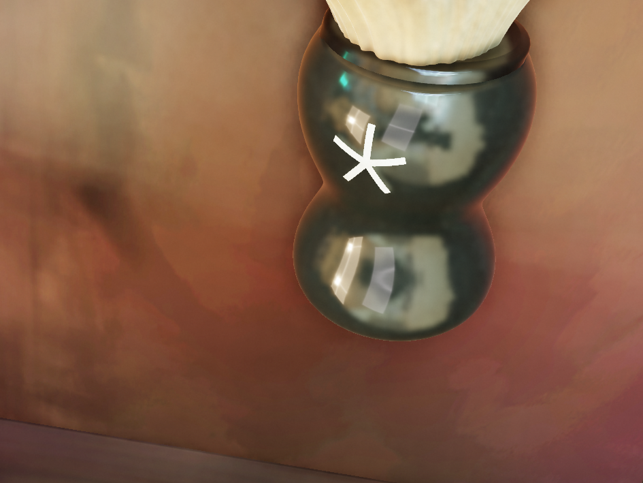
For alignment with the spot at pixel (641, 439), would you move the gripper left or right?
right
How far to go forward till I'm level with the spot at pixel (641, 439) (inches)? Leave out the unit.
3.3
